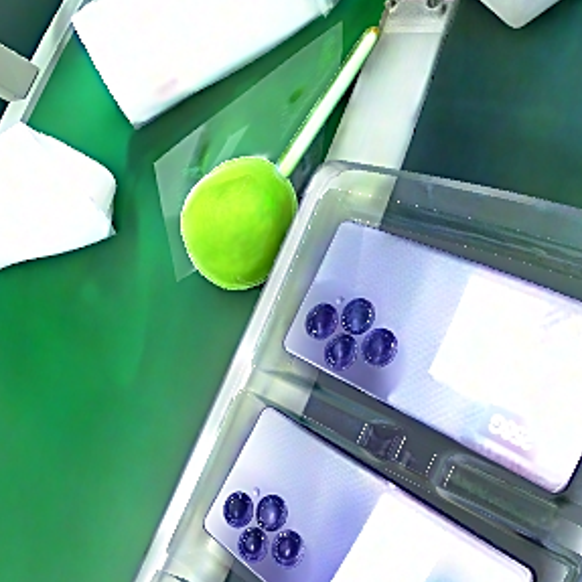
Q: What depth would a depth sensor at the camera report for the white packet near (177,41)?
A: That's 44.9 centimetres.
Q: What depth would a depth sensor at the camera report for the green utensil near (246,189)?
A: That's 33.3 centimetres.
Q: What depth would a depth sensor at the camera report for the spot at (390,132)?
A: That's 34.3 centimetres.
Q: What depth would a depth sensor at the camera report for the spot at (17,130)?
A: That's 41.4 centimetres.
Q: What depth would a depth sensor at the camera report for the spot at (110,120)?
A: That's 54.1 centimetres.
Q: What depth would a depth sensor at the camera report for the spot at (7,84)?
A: That's 63.5 centimetres.
